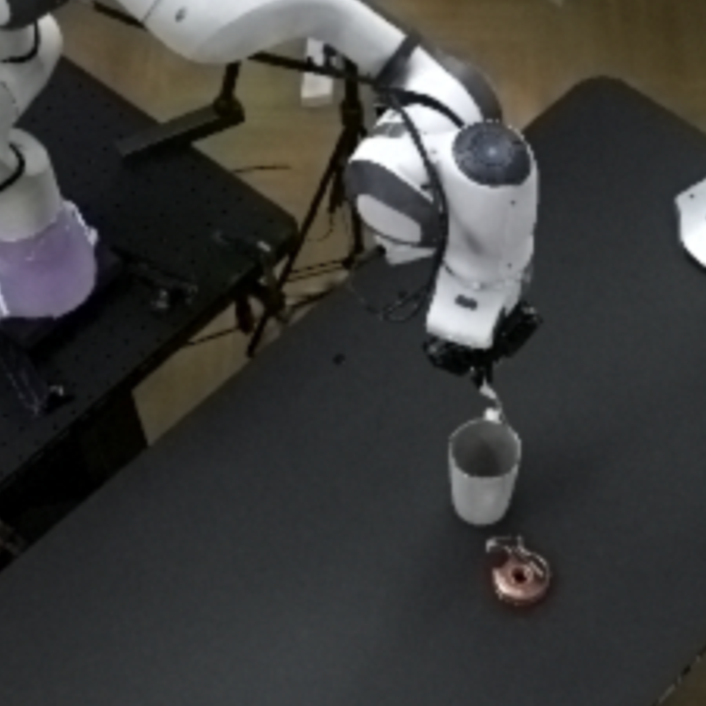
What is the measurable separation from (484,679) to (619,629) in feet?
0.57

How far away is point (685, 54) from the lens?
326.9 cm

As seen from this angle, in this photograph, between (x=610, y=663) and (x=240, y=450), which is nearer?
(x=610, y=663)

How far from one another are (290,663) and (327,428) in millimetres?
329

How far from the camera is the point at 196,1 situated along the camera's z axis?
4.138ft

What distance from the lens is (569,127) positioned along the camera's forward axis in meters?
2.14

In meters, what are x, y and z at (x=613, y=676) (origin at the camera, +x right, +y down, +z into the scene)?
(0.305, 0.378, 1.648)

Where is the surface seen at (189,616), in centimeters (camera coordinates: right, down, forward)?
(-19.6, 31.6, 171.4)

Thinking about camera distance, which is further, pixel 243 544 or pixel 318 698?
pixel 243 544

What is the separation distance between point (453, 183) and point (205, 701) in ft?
2.37

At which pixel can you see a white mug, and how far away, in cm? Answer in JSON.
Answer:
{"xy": [484, 472], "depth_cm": 179.1}

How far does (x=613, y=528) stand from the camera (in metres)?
1.76

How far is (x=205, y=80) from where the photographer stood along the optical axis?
3.27 meters

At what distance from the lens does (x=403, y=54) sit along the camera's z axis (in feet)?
4.44

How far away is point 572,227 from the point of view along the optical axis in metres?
2.03

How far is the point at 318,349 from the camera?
6.332ft

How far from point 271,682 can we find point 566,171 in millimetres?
875
